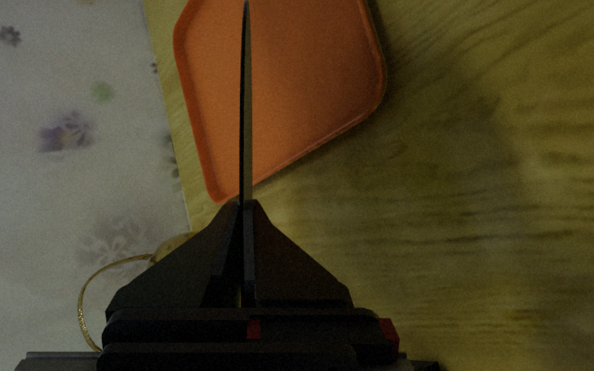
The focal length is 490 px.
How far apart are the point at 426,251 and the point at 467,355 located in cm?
6.6

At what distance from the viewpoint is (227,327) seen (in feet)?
0.33

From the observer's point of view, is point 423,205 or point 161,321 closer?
point 161,321

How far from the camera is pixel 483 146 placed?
0.892 ft

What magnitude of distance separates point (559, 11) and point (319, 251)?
9.65 inches

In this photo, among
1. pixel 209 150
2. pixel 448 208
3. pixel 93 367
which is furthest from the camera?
pixel 209 150

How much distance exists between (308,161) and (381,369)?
0.31 m

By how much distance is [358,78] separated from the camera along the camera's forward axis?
1.116 ft

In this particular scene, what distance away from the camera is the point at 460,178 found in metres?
0.29

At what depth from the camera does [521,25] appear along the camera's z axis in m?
0.25

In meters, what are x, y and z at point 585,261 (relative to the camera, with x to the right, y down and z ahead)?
(0.133, 0.036, 0.237)

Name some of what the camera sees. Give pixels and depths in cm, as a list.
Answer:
- black disc [244, 44]: 18.3 cm
- gold teapot [178, 241]: 51.2 cm

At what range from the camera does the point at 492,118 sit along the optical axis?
265 mm

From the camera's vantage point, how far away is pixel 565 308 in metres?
0.25

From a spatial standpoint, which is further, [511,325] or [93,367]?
[511,325]

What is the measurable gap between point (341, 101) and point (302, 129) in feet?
0.18

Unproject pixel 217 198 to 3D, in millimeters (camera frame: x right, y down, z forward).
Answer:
(-90, 15, 539)

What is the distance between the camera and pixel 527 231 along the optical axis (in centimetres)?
25.8
